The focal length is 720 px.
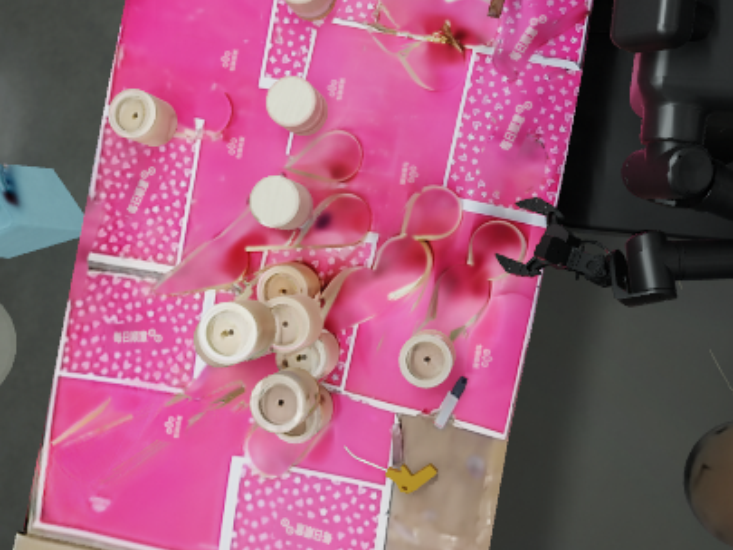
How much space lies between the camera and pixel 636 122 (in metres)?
1.988

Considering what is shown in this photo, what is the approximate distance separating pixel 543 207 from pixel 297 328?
1.952 feet

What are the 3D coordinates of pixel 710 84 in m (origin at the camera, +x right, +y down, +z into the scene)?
(0.538, -0.298, 1.082)

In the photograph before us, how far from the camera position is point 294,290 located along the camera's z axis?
174.6 cm

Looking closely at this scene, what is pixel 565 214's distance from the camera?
2.029 m

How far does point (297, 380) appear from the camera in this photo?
63.05 inches

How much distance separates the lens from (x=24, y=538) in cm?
199.6

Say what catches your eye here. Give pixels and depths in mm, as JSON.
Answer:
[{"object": "beige cylinder", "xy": [424, 369], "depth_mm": 1691}]

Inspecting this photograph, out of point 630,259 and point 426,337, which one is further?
point 426,337

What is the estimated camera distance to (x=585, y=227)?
2024 millimetres

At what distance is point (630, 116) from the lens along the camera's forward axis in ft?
6.529

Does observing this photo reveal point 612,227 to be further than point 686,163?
Yes

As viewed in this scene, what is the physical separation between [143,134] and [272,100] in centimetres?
33.8

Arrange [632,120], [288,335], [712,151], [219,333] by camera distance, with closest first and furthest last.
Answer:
[219,333] → [288,335] → [712,151] → [632,120]

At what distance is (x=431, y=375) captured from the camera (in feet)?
5.537

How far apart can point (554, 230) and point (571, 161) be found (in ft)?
2.304

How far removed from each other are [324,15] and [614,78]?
84.4 cm

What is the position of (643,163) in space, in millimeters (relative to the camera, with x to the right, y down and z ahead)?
(462, -185, 1172)
